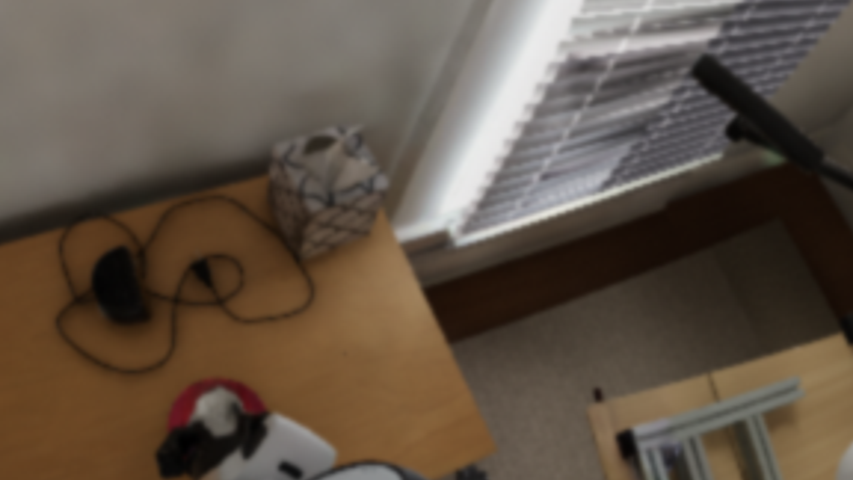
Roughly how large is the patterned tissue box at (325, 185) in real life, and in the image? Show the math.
Physical size ≈ 16.1 cm
Edges: (306, 136), (348, 242)
Apparent size = √((348 - 306)² + (242 - 136)²) = 114 px
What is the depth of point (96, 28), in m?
0.656
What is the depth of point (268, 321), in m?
0.864
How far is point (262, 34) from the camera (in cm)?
77.1
